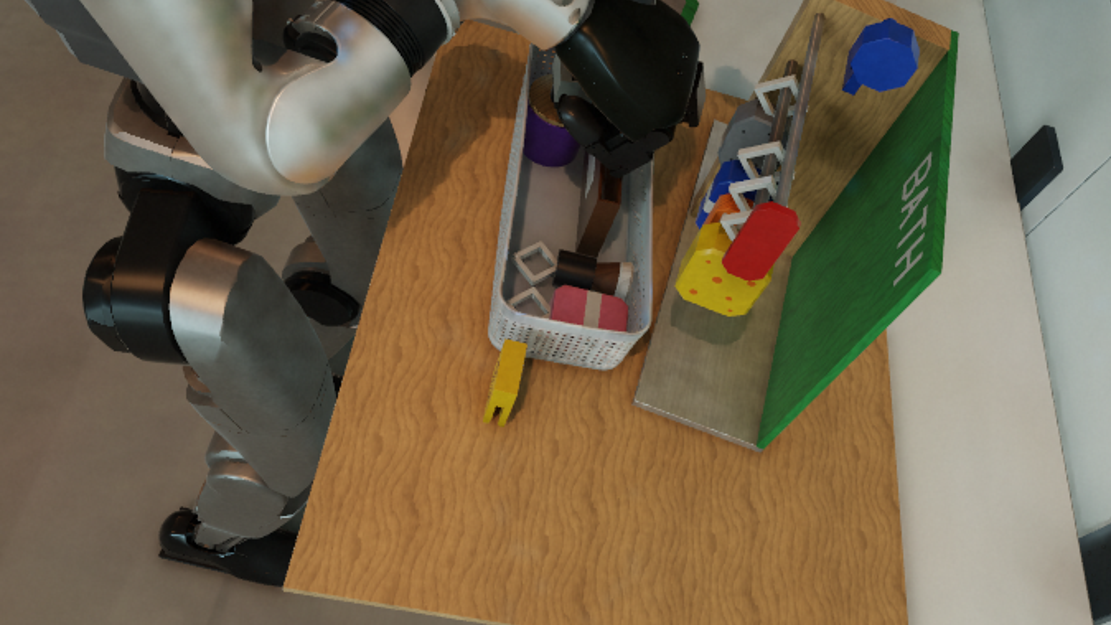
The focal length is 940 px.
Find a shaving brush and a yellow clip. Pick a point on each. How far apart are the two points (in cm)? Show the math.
Shaving brush: at (569, 264), depth ≈ 63.3 cm
Yellow clip: at (505, 363), depth ≈ 56.1 cm
Offset across the image ≈ 7.3 cm
Depth offset = 63.3 - 56.1 = 7.2 cm
Straight-line distance = sqrt(offset across the image^2 + depth offset^2) = sqrt(7.3^2 + 7.2^2) = 10.3 cm
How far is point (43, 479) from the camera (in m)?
1.212
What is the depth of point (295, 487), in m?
0.907
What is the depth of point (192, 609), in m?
1.186
